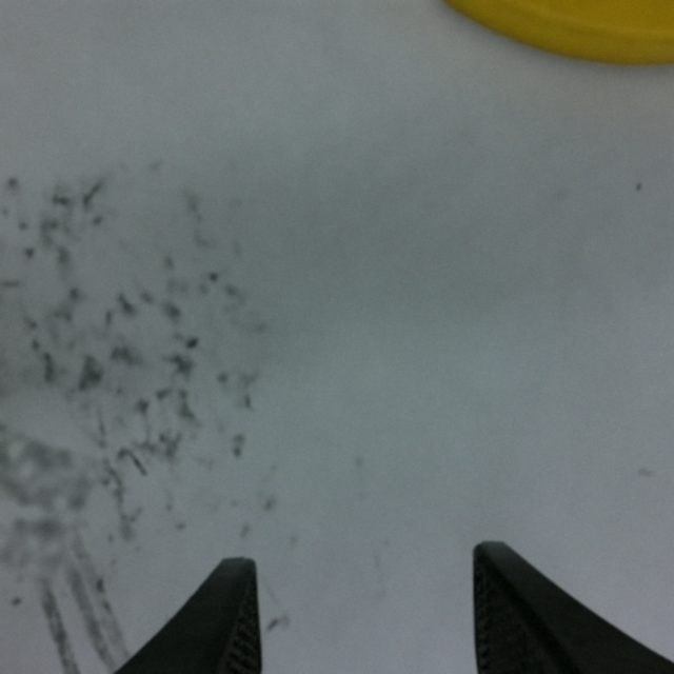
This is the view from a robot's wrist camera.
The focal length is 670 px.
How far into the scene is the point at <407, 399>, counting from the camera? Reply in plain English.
From where the picture was taken, the point at <407, 399> is about 204 mm away.
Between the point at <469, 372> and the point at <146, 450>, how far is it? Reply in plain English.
The Euclidean distance from the point at <146, 450> to the point at <469, 372> measures 100 mm.
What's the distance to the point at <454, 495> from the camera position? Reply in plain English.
From the lens, the point at <454, 495> is about 201 mm away.
